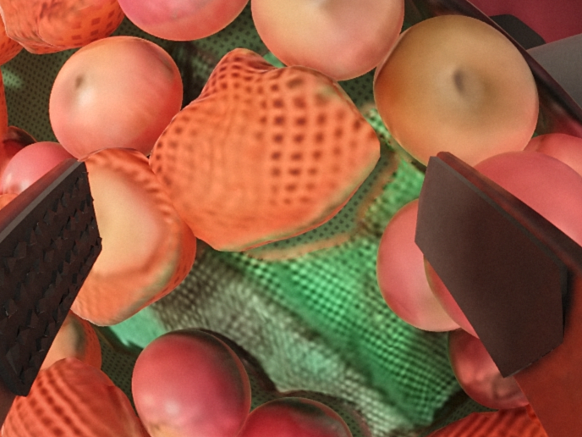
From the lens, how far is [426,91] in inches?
6.14

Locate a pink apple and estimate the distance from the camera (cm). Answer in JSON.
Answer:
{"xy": [185, 398], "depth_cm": 19.1}

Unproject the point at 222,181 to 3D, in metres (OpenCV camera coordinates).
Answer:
(-0.033, -0.018, 0.180)

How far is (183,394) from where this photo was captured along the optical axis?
192 millimetres

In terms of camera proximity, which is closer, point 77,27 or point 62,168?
point 62,168

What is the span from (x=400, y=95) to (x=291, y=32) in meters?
0.058

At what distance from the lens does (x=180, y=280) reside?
18.5 centimetres

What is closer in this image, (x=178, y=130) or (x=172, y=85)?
(x=178, y=130)

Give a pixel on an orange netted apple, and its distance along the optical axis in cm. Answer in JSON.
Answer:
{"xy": [310, 147], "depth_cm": 17.1}

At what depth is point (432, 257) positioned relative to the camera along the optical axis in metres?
0.089

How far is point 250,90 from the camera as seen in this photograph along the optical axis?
0.179 m

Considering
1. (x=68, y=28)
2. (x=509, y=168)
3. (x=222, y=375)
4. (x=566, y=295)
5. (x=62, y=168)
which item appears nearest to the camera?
(x=566, y=295)

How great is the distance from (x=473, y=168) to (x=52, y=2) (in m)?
0.217

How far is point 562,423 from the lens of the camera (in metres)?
0.043

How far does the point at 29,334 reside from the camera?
0.052 meters

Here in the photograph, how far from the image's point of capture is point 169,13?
161 mm

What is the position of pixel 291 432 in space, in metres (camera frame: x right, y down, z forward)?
(0.003, 0.124, 0.199)

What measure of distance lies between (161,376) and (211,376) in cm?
2.9

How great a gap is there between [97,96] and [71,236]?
0.135 meters
